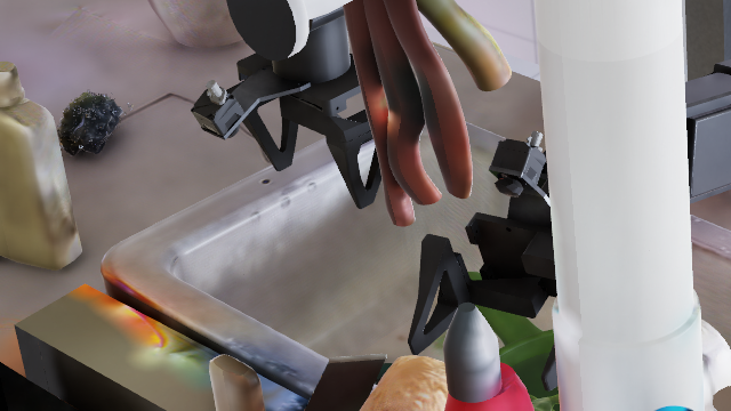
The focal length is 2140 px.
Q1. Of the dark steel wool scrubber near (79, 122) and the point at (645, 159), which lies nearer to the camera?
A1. the point at (645, 159)

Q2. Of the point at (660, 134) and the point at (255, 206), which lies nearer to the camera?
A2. the point at (660, 134)

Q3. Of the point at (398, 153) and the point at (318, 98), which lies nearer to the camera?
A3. the point at (398, 153)

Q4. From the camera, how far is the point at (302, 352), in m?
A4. 1.49 m

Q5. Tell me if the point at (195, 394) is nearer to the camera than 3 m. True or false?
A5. true

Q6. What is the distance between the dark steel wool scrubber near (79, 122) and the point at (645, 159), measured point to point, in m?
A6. 0.87 m

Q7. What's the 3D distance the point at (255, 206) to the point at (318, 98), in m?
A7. 0.17 m

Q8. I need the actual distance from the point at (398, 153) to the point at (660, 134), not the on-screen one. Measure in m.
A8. 0.26 m

